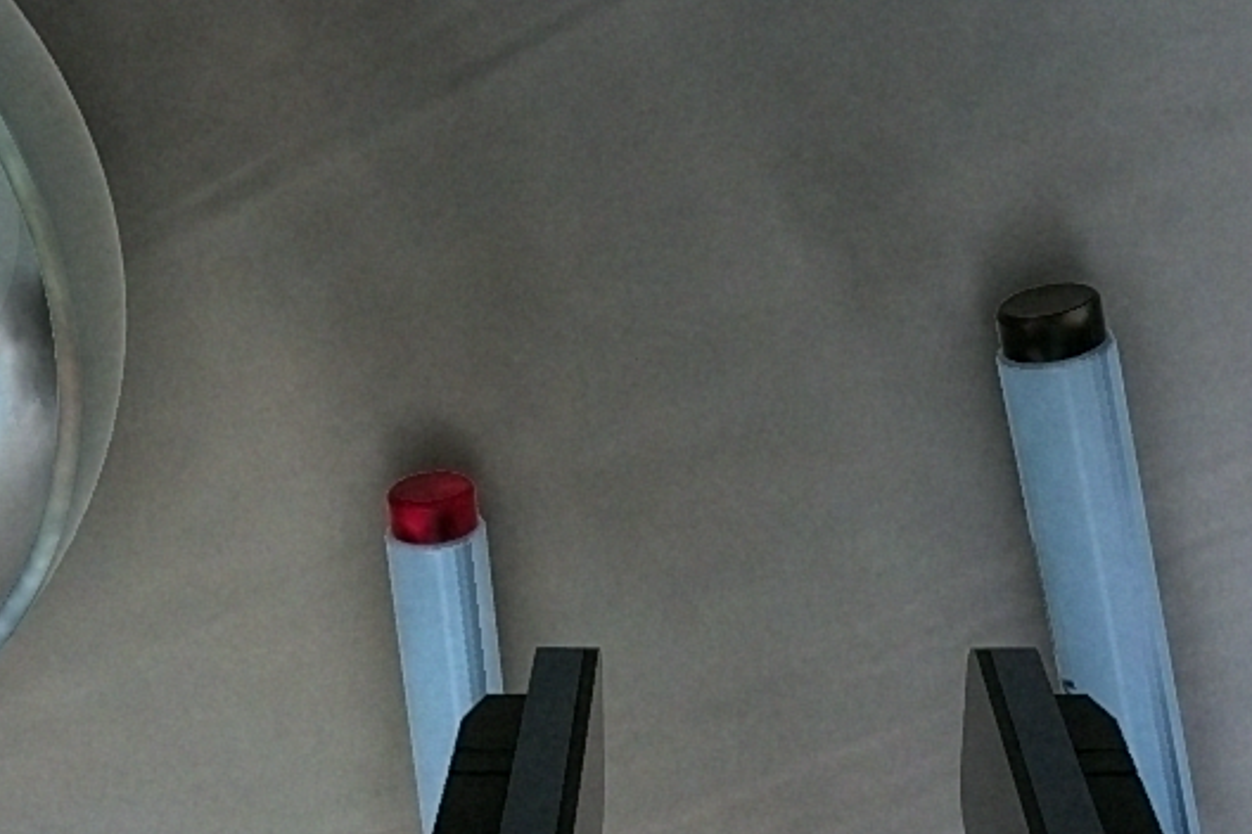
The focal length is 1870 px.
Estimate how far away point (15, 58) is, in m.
0.193
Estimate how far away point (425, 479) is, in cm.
25.4
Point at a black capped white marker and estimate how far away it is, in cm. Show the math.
Location: (1089, 401)
Edges: (1043, 592), (1154, 570)
Apparent span = sqrt((1154 - 1043)^2 + (592 - 570)^2) = 113 px
True span ≈ 1.4 cm
Distance = focal length * true span / apparent span = 1870 * 1.4 / 113 = 23.2 cm
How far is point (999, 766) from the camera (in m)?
0.181
